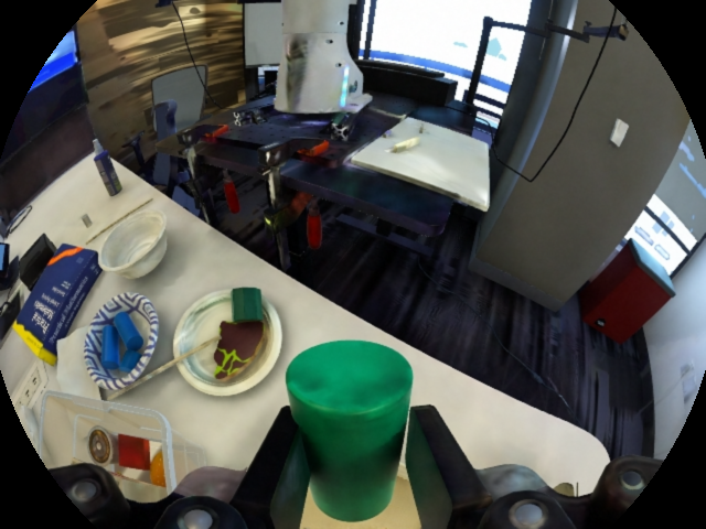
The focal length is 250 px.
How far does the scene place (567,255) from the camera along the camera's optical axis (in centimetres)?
102.3

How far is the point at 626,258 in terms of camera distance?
36.85 inches

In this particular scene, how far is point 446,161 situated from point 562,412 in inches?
55.94

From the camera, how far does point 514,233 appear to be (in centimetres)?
114.2

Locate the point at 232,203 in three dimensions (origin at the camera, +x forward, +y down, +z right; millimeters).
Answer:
(480, -128, -253)

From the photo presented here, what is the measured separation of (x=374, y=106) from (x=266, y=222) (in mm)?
412

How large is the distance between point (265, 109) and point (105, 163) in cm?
52.6

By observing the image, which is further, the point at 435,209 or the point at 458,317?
the point at 458,317

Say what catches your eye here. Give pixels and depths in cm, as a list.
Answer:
- green cylinder (353, 462): 4.4 cm
- white bowl (131, 239): 36.3 cm
- blue book (72, 267): 27.6 cm
- red bin (634, 281): 85.3 cm

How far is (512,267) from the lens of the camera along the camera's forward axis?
1273mm

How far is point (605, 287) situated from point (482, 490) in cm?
198.2

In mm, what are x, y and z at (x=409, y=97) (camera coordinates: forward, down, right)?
(722, -571, 194)

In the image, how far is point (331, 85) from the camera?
0.337 meters

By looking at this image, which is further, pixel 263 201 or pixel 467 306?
pixel 263 201

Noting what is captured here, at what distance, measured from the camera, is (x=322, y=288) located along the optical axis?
4.191 feet

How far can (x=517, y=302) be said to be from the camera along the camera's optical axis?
130.7 centimetres

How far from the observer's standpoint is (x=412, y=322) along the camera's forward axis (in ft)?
3.889

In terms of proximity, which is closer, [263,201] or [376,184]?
[376,184]
